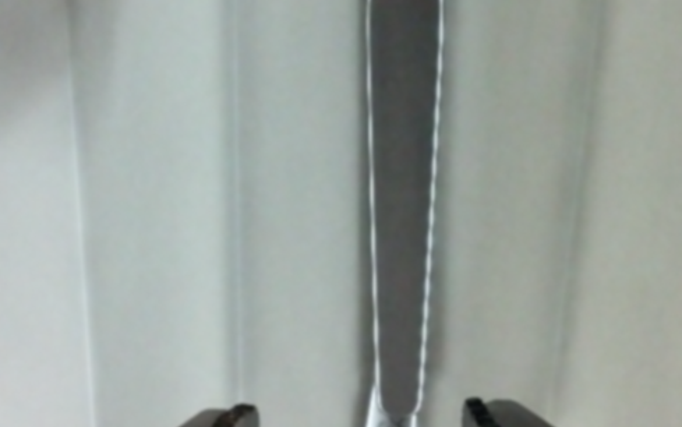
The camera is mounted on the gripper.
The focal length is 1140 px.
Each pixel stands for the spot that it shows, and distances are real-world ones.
Input: dist the spot at 94,334 to the spot at 255,147?
Output: 48mm.
Input: Are the camera and the spot at 215,66 separated by more than 300mm?
Output: No.
Input: The spot at 94,334: less than 200mm from camera?
Output: Yes.
Input: Which object has the greater depth, the spot at 656,120 or the spot at 522,150?
Output: The spot at 522,150.
Input: Give me the range from the camera to the spot at 110,285.
Output: 130mm.
Input: Could you check if the spot at 530,130 is closer to the camera than 300mm?
Output: Yes.
Input: From the camera, how far is the spot at 255,147?
Output: 167mm.
Input: If you measured straight from the spot at 110,285 to the spot at 215,66 with a ruler, what would you get?
Output: 39mm.
